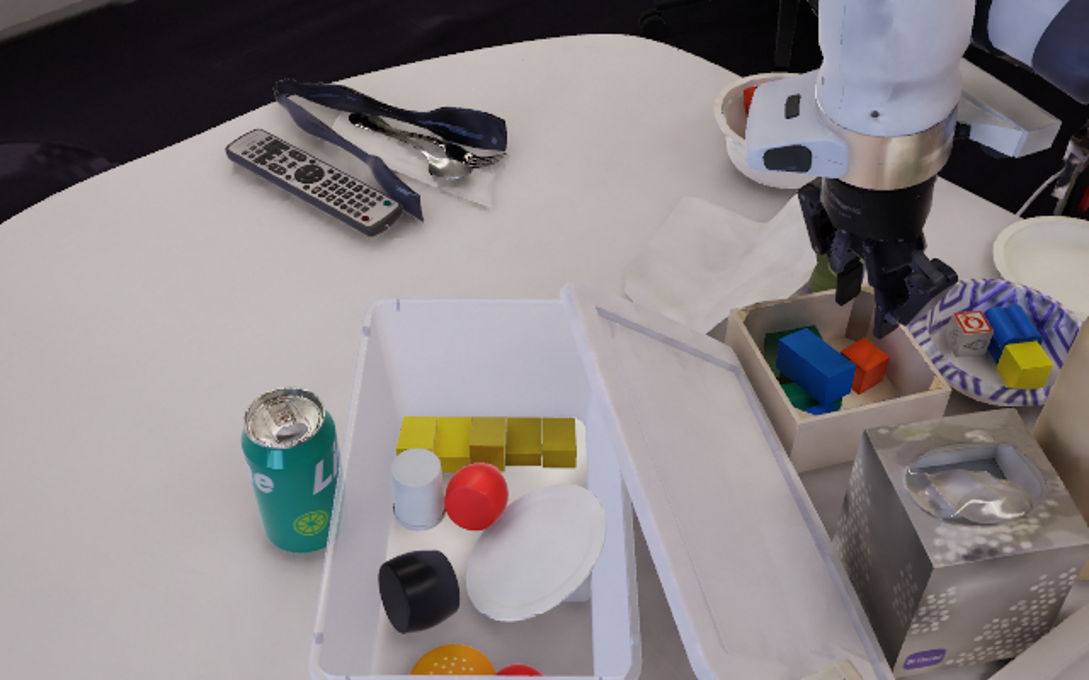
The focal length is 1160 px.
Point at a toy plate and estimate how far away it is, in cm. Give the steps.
Position in the image: (548, 534)
Edge pixels: (479, 610), (595, 494)
Size in the image = √((595 − 479)² + (610 − 494)²) = 164 px
Physical size ≈ 11.3 cm
Distance from the camera = focal length × physical size ÷ size in the image = 1160 × 11.3 ÷ 164 = 79.9 cm
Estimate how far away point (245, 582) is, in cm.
83.6
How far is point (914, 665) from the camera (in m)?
0.78
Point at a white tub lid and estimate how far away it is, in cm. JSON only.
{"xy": [771, 543], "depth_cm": 79.5}
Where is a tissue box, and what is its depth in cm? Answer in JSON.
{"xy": [933, 521], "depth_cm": 72.2}
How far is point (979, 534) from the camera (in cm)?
71.5
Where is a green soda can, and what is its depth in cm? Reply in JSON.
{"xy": [288, 437], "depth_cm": 77.8}
